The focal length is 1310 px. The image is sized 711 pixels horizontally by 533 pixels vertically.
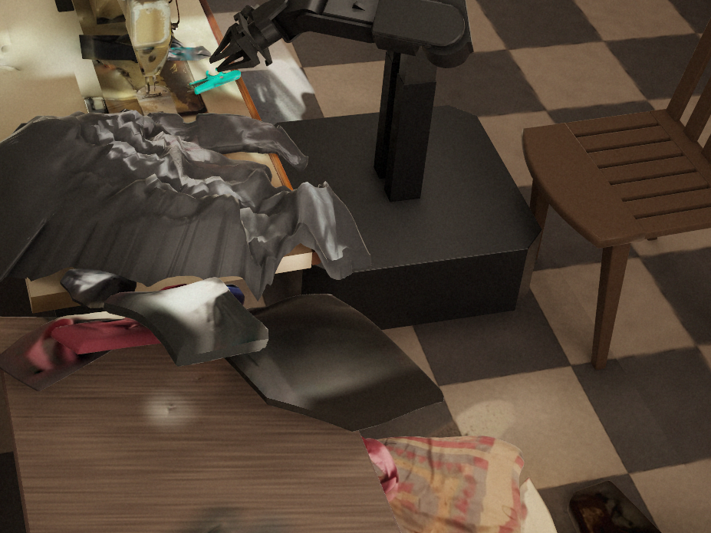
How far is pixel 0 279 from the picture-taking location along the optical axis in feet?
7.057

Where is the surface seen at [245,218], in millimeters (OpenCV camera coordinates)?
(-186, -82, 2224)

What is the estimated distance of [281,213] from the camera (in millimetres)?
2250

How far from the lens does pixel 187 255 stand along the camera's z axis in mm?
2144

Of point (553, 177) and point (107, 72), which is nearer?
point (107, 72)

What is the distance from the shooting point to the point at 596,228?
115.39 inches

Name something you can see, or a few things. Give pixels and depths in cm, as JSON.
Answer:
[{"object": "black-and-white curved sheet", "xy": [178, 324], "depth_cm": 187.4}, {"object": "brown chair", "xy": [568, 163], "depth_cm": 310.2}, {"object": "crimson folded fabric", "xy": [104, 333], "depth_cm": 195.0}, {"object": "dark grey garment", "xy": [43, 213], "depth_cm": 216.3}, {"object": "dark curved panel", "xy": [327, 376], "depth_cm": 195.4}]

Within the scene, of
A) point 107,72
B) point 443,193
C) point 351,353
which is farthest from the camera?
point 443,193

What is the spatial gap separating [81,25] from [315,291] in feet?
2.730

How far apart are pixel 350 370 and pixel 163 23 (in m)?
0.820

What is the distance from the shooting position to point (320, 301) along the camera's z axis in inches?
84.28

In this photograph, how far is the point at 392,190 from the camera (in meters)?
3.234

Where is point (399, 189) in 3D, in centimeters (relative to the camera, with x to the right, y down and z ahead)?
(11.0, -19.0, 324.0)

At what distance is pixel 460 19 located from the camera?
7.797 ft

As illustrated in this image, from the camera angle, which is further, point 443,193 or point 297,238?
point 443,193

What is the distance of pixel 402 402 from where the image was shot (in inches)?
78.15

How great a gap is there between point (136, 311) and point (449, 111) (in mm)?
1822

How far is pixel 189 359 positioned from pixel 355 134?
1.698 meters
